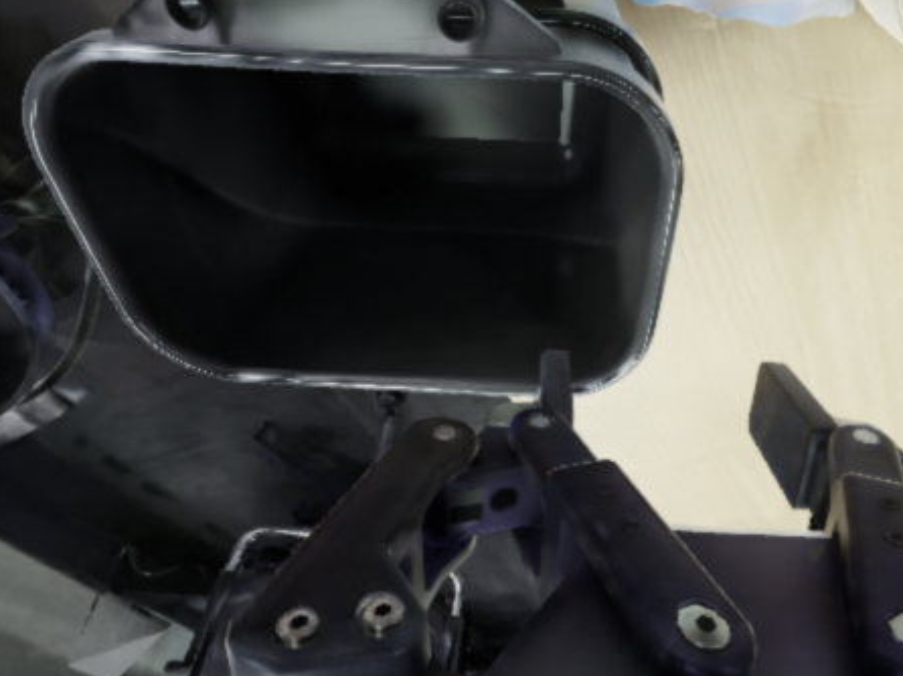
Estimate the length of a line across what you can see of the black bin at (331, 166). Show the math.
Real size ≈ 19.3 cm
Opposite edges: (36, 162), (681, 194)
Apparent size = √((681 - 36)² + (194 - 162)²) = 646 px
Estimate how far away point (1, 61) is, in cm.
111.5
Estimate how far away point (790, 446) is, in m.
0.144
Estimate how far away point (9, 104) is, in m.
1.168
